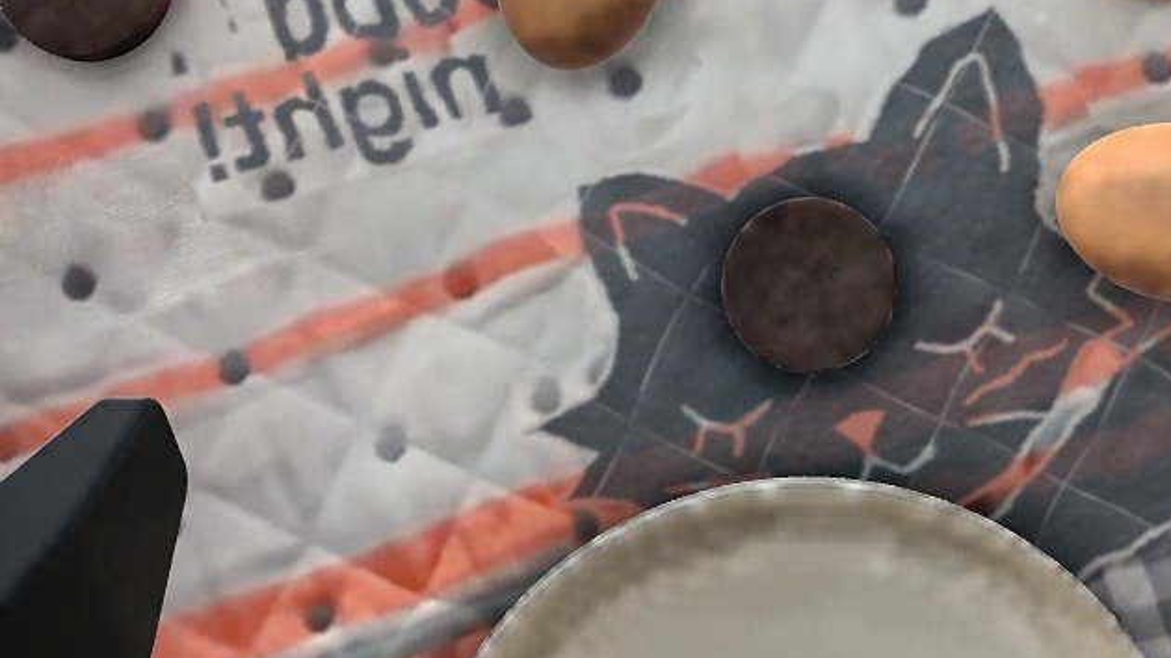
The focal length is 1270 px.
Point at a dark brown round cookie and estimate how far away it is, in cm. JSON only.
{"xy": [777, 274], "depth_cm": 32.8}
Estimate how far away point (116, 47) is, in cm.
33.3
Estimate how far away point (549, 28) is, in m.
0.304
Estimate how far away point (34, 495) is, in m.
0.087
